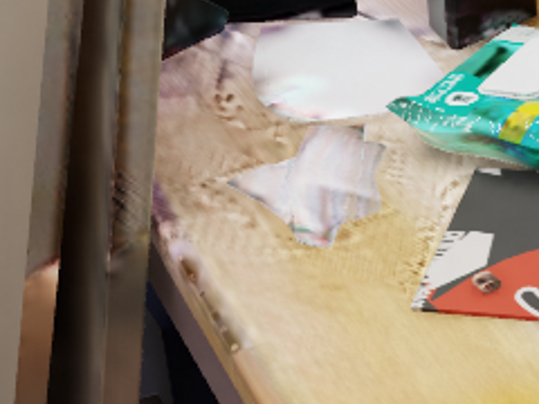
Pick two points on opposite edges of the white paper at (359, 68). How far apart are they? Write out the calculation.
Physical span ≈ 17.5 cm
Opposite edges: (251, 75), (435, 64)
Span in pixels = √((435 - 251)² + (75 - 64)²) = 184 px
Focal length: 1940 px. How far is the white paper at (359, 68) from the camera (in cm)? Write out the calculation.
Depth = focal length · physical span / span in pixels = 1940 · 17.5 / 184 = 184.5 cm
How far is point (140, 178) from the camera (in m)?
1.594
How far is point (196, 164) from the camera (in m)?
1.706
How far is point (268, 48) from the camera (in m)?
1.889
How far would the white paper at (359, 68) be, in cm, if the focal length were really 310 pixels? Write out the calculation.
Depth = focal length · physical span / span in pixels = 310 · 17.5 / 184 = 29.5 cm
